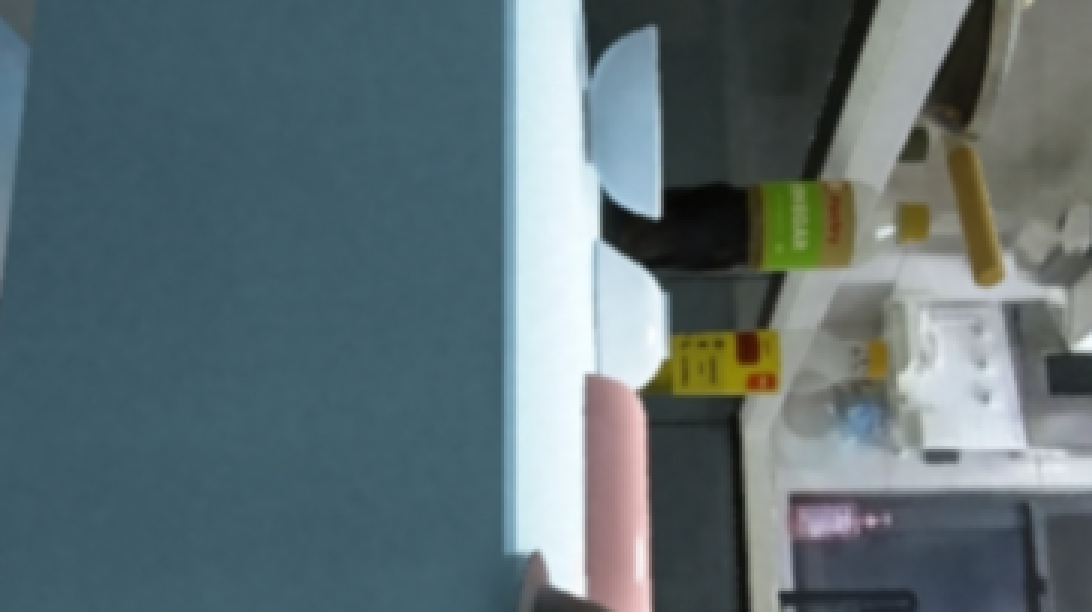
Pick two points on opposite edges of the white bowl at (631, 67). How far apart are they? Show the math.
Actual size ≈ 8.2 cm
Edges: (621, 39), (621, 204)
Size in the image = 204 − 39 = 165 px
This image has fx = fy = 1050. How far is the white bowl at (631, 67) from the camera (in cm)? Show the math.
Depth = focal length × actual size / size in the image = 1050 × 8.2 / 165 = 52.2 cm
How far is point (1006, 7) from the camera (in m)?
1.06
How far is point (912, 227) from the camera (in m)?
0.78
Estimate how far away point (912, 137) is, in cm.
172.1
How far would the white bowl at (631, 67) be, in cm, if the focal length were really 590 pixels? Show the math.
Depth = focal length × actual size / size in the image = 590 × 8.2 / 165 = 29.3 cm
